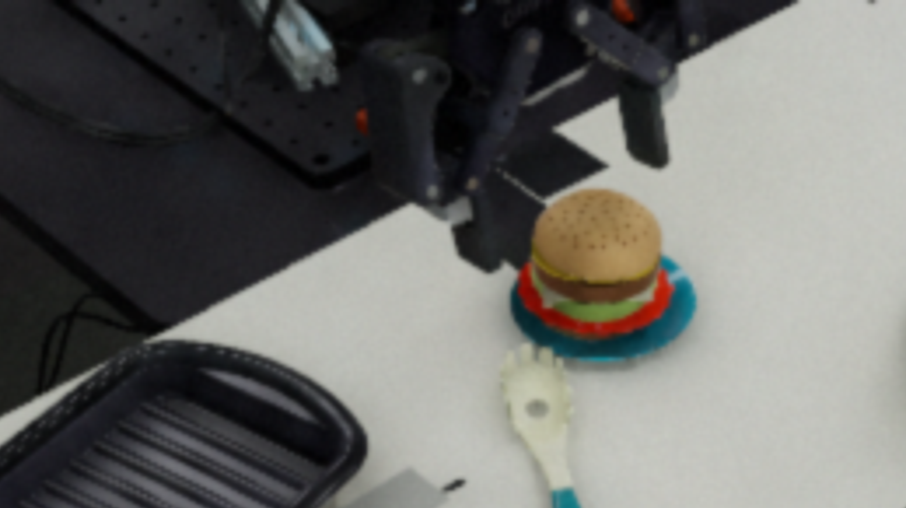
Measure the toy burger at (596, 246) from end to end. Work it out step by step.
Actual span ≈ 7.8 cm
Edge pixels: (596, 189), (596, 339)
Span in pixels = 339 - 189 = 150 px
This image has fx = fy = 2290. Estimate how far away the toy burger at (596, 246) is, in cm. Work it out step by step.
Depth = focal length × actual span / span in pixels = 2290 × 7.8 / 150 = 119.1 cm
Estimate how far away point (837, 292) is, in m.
1.249
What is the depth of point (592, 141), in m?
1.343
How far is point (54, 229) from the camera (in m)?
1.335
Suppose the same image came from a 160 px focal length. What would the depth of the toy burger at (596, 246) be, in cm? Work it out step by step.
Depth = focal length × actual span / span in pixels = 160 × 7.8 / 150 = 8.3 cm
